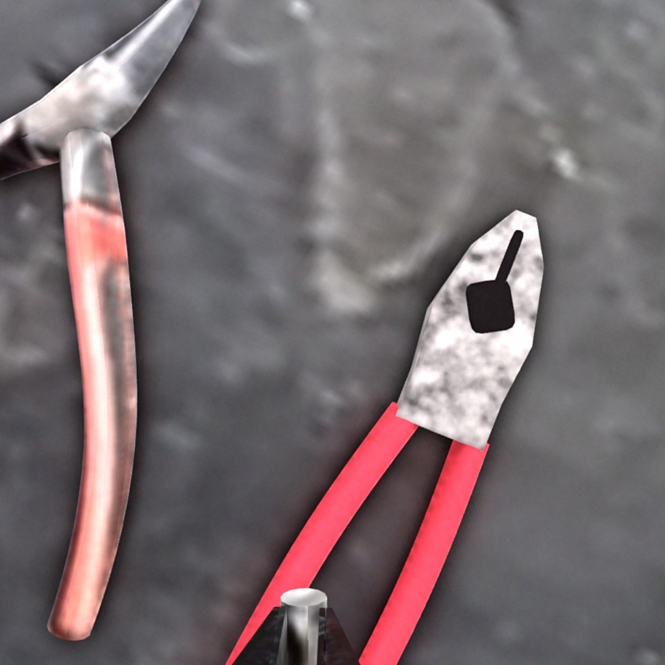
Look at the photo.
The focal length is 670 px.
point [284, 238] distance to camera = 20 cm
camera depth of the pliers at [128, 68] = 18 cm
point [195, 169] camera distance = 20 cm
